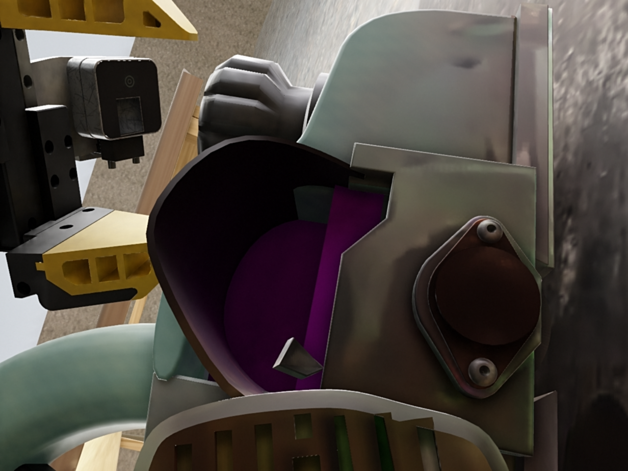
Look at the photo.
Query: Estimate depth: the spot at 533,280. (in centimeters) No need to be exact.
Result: Depth: 11 cm.
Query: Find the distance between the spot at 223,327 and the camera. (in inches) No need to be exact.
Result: About 6 in.
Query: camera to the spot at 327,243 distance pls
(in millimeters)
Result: About 135 mm from the camera.
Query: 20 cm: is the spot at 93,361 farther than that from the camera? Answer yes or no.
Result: no
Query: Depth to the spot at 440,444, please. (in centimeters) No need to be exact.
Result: 7 cm from the camera.
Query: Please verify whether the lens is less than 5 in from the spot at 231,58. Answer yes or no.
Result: no
